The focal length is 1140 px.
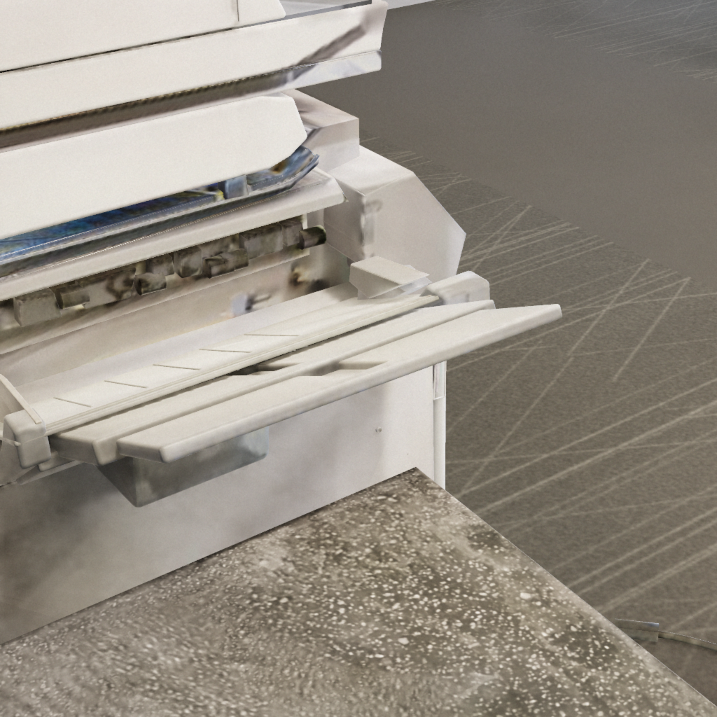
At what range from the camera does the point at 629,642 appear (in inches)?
23.10

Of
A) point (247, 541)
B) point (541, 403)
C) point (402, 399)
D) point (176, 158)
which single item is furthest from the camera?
point (541, 403)

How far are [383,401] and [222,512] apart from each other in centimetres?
19.5

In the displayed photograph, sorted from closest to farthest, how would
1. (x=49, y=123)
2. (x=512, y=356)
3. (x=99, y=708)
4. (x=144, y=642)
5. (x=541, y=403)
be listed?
(x=99, y=708) → (x=144, y=642) → (x=49, y=123) → (x=541, y=403) → (x=512, y=356)

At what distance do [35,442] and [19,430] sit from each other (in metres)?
0.015

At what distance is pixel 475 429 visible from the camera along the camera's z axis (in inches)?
90.90

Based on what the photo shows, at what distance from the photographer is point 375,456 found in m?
1.172

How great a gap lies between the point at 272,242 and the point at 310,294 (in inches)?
3.72

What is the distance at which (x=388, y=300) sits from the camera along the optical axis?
998 mm

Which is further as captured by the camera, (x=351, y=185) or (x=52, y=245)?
(x=351, y=185)

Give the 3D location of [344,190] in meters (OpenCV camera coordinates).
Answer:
(-0.013, -0.153, 1.041)

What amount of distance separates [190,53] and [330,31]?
0.413 feet

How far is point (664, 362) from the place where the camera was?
2508mm

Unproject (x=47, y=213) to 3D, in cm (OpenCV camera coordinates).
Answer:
(-23.7, -11.0, 87.0)

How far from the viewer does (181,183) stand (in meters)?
0.922

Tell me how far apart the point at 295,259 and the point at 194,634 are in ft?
1.773

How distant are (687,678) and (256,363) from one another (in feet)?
3.601

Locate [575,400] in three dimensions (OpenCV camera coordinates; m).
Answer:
(0.454, 0.087, 2.389)

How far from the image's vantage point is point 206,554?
109.9 cm

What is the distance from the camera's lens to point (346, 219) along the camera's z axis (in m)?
1.048

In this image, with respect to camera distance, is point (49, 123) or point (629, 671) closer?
point (629, 671)

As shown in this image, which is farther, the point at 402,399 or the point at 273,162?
the point at 402,399

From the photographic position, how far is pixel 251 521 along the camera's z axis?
1.114m
